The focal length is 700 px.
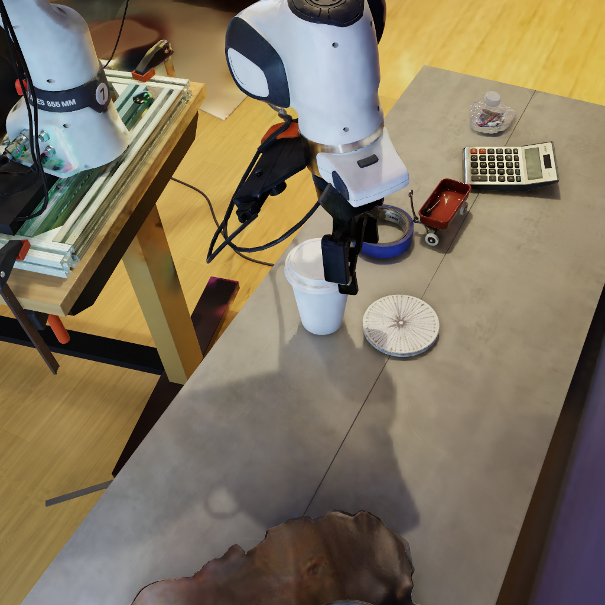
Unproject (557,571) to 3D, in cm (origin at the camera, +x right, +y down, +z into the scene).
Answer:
(23.1, 24.3, 63.4)

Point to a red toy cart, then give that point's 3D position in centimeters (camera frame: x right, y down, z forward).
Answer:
(443,217), at (21.3, -12.9, 105.7)

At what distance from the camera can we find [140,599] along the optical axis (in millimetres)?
692

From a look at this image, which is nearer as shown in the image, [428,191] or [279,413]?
[279,413]

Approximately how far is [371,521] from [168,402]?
1.016m

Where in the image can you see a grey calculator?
(491,169)

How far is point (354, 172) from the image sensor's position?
68.4 cm

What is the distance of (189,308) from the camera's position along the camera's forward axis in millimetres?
2001

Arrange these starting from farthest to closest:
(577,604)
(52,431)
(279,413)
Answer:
(52,431) > (279,413) > (577,604)

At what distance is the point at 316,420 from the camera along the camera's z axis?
34.09 inches

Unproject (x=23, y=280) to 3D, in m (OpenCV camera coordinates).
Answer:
(-0.439, -0.035, 1.101)

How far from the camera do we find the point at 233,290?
187.7 cm

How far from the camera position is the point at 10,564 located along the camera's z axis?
1538 millimetres

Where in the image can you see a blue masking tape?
(396, 218)

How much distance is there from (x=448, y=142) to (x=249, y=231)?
107.0 cm

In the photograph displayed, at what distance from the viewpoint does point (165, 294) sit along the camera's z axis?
1.462 meters

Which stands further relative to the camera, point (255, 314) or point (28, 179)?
point (28, 179)

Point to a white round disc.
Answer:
(396,318)

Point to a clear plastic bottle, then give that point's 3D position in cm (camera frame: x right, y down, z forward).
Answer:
[478,110], at (30.5, -33.2, 121.0)

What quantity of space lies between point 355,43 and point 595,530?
17.39 inches

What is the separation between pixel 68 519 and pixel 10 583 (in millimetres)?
171

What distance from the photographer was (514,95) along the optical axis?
129.9cm
